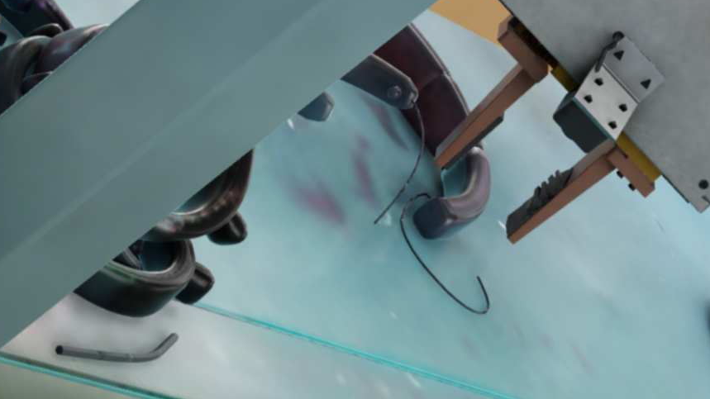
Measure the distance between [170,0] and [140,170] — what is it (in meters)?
0.051

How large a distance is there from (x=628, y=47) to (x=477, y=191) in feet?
0.332

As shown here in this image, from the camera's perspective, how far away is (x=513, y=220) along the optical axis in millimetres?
1316

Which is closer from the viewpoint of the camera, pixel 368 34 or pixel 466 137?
pixel 368 34

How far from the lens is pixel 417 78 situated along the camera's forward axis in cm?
136.8

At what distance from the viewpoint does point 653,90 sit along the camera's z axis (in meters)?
1.278

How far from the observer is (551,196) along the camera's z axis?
130.4 centimetres

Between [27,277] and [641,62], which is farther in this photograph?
[641,62]

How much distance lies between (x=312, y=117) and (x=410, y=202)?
0.337ft

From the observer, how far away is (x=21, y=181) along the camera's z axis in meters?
0.852

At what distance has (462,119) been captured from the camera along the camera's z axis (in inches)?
53.51

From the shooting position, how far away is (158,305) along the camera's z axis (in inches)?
38.62

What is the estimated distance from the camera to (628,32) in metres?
1.272

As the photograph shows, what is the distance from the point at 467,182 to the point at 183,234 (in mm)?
359

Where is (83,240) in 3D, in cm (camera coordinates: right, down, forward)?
(-8.2, 1.2, 85.7)

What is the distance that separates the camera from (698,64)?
50.12 inches

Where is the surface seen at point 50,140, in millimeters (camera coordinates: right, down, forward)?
(-91, -18, 850)

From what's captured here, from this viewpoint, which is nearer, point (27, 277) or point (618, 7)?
point (27, 277)

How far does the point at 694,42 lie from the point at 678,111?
0.032 metres

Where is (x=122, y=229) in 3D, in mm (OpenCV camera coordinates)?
(-70, 9, 861)

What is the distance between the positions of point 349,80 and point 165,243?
282mm
